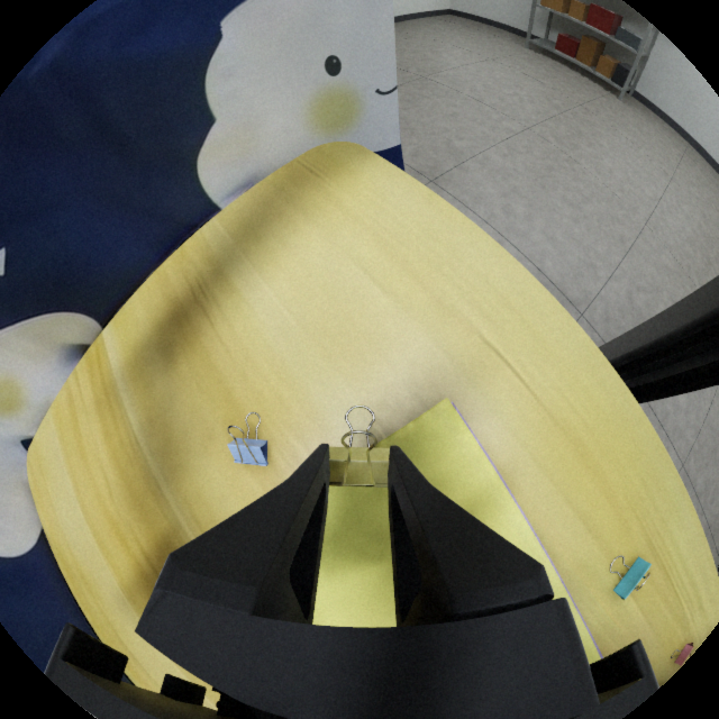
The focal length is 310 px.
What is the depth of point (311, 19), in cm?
13.6
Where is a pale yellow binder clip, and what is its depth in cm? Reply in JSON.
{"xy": [364, 471], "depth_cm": 11.4}
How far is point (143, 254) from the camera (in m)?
0.225
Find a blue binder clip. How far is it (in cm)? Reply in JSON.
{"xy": [249, 449], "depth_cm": 18.0}
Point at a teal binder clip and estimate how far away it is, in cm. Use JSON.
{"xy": [626, 582], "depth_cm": 12.2}
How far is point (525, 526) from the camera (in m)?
0.154
